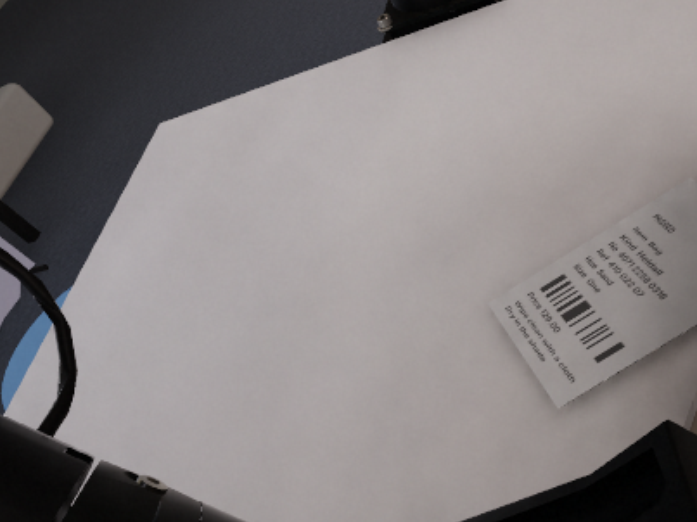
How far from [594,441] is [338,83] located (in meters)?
0.293

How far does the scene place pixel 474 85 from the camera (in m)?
0.358

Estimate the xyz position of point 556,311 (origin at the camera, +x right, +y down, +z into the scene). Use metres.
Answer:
(0.075, 0.019, 0.241)

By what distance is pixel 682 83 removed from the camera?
0.284 meters

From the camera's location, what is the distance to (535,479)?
210mm

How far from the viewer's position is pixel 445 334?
0.864ft

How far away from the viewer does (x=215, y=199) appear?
415mm

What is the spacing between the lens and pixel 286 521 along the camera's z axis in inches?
9.71

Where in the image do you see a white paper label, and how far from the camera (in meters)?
[678, 263], 0.228 meters

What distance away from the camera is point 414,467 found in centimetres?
23.4

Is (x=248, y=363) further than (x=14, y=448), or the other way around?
(x=248, y=363)

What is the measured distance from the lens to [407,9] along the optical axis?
428mm

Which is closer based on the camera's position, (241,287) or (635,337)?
(635,337)

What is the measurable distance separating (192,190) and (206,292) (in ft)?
0.333

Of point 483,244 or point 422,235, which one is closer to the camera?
point 483,244

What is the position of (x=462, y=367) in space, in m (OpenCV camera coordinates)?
(0.043, 0.040, 0.250)

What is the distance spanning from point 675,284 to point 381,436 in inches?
4.60

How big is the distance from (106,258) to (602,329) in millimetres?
319
